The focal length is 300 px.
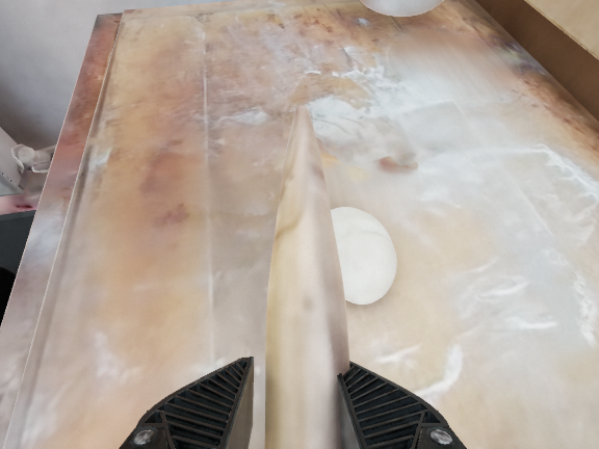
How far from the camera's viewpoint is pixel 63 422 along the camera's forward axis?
17.0cm

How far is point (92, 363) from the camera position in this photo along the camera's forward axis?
7.35 inches

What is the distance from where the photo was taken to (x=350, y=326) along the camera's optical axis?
20.3 cm

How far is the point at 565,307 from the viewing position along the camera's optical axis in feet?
0.70

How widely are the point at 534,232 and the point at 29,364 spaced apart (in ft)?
1.21

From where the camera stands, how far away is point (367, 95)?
33.2cm

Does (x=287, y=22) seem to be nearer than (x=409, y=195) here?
No

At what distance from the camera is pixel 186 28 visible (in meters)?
0.40

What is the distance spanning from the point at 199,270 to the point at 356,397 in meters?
0.16

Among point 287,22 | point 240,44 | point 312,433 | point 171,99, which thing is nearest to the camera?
point 312,433

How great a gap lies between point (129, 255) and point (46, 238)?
0.09 metres

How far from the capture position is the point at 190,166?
27.3 cm

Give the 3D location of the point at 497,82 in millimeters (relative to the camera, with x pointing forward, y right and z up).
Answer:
(350, 224, 161)

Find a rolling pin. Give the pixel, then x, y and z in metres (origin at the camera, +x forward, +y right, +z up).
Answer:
(315,299), at (0.111, 0.006, -0.028)

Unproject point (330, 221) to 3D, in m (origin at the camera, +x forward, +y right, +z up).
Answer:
(0.138, 0.014, 0.001)

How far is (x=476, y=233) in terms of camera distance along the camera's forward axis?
244 mm

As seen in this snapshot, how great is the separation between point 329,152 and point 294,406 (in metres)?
0.23

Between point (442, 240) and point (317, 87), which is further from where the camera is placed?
point (317, 87)
